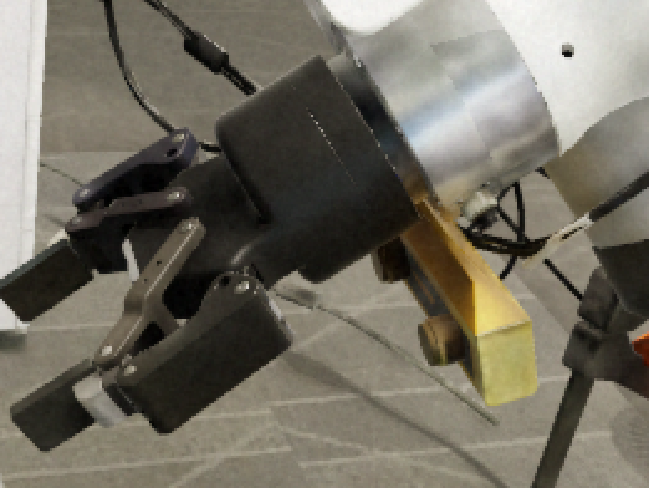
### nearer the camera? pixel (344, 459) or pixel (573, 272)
pixel (344, 459)

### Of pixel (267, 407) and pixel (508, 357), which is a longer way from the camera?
pixel (267, 407)

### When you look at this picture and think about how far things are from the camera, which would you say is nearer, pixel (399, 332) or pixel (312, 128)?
pixel (312, 128)

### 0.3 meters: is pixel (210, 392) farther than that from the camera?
yes

